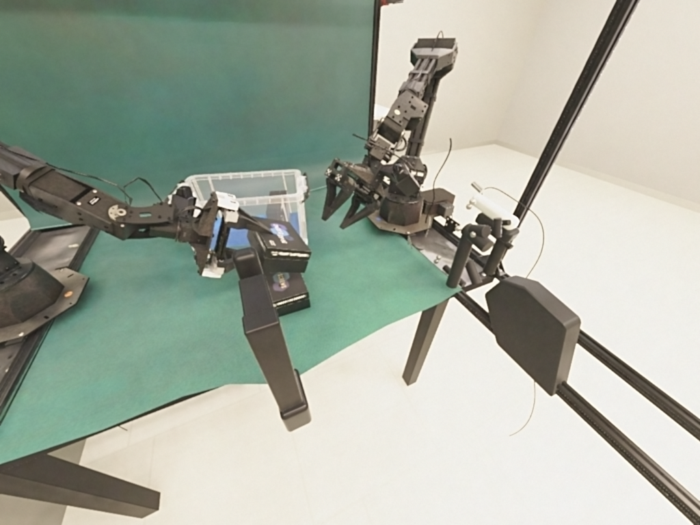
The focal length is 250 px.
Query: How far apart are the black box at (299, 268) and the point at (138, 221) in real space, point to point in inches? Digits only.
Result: 10.2
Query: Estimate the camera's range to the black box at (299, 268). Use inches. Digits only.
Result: 19.8
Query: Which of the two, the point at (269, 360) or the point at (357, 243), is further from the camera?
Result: point at (357, 243)
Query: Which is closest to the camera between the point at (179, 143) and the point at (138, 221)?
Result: point at (138, 221)
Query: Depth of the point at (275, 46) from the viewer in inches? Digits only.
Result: 29.8
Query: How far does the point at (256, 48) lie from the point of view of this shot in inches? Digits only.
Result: 29.2
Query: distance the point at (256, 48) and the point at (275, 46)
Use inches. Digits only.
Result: 2.3
